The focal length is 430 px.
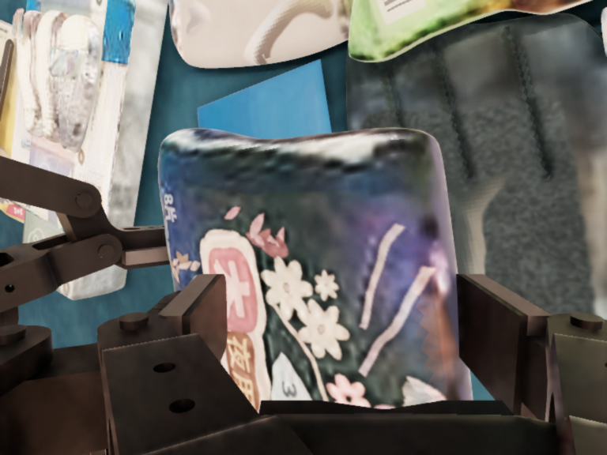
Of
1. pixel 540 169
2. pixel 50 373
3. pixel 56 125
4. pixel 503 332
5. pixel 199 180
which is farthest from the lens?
pixel 56 125

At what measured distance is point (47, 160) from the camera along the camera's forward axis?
0.34 meters

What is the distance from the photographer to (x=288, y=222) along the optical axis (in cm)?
12.3

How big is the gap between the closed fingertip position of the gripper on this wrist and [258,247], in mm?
31

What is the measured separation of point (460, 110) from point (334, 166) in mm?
137

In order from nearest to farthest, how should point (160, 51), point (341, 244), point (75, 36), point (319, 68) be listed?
point (341, 244) → point (319, 68) → point (75, 36) → point (160, 51)

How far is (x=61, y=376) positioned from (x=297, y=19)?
0.785ft

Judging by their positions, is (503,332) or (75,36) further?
(75,36)

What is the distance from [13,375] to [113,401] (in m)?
0.03

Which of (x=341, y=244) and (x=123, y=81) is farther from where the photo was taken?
(x=123, y=81)

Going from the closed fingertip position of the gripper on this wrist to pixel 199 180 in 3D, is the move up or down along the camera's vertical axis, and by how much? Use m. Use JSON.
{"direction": "up", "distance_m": 0.039}

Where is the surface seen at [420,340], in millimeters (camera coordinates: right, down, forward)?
(30, 29, 110)

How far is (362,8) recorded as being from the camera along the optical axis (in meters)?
0.21

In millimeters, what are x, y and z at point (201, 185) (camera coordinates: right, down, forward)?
(-33, -14, 142)

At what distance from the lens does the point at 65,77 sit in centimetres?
29.4

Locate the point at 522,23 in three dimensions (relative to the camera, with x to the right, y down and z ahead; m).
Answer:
(0.103, -0.096, 0.203)

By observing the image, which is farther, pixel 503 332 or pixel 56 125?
pixel 56 125

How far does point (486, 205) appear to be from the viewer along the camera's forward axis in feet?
0.72

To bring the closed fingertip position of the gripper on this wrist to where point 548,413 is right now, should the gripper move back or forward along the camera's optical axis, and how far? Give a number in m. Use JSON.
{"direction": "back", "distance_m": 0.063}

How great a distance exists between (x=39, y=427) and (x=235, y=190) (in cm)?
8.1

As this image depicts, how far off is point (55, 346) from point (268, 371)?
407mm

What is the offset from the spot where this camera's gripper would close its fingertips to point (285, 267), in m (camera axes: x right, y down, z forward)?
(-0.015, -0.011, 0.005)

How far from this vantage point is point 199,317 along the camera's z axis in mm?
91

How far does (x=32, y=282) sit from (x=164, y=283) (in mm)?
232

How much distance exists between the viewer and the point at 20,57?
318 millimetres

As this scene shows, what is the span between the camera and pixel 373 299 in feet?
0.36

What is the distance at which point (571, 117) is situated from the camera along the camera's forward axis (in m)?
0.20
